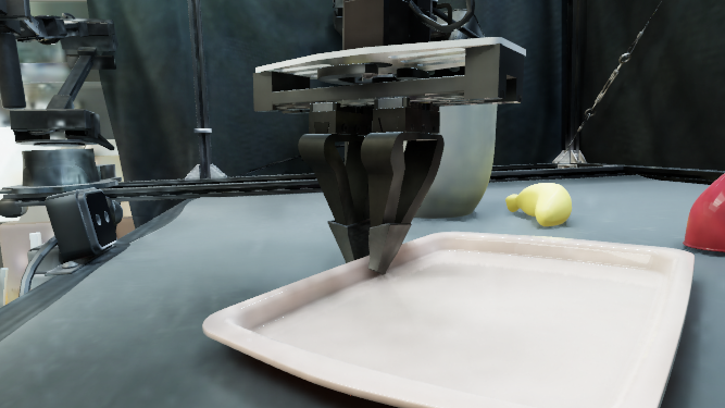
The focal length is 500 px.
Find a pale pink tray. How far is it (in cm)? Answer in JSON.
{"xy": [465, 336], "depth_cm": 18.8}
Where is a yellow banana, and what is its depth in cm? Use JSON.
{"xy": [558, 207], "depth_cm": 41.7}
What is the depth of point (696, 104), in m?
0.754
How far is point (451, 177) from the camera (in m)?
0.458
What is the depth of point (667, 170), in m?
0.772
